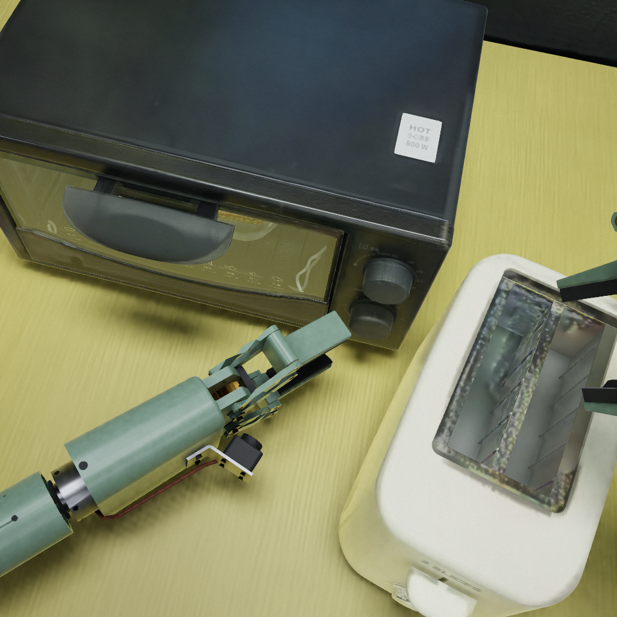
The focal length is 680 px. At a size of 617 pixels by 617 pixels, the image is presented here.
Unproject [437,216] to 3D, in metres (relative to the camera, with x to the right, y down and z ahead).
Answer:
(0.086, -0.061, 0.453)

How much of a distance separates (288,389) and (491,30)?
1.897 ft

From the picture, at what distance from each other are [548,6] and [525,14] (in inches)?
1.10

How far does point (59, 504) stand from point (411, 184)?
12.19 inches

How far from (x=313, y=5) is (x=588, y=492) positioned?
15.99 inches

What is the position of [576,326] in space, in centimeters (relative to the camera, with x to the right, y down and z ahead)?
(19.5, 1.3, 49.4)

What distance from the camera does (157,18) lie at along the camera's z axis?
51.5cm

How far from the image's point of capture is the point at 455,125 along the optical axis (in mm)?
491

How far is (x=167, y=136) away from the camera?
0.465m

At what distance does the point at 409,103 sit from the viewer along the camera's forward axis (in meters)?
0.497

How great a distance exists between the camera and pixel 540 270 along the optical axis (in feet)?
1.570

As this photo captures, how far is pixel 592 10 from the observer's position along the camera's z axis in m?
0.804

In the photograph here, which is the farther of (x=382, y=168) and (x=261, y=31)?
(x=261, y=31)

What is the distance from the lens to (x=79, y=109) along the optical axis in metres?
0.469

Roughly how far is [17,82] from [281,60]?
187 millimetres

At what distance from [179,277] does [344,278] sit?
0.480ft

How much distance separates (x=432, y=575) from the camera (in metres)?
0.415

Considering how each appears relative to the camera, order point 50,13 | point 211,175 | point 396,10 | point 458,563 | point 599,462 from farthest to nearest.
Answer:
point 396,10 > point 50,13 > point 211,175 > point 599,462 > point 458,563

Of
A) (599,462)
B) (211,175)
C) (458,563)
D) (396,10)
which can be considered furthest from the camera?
(396,10)

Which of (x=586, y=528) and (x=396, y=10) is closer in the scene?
(x=586, y=528)

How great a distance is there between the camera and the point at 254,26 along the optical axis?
52.0 cm

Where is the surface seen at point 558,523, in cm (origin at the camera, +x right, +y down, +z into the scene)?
(14.6, 12.6, 39.9)

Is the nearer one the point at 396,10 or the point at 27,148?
the point at 27,148
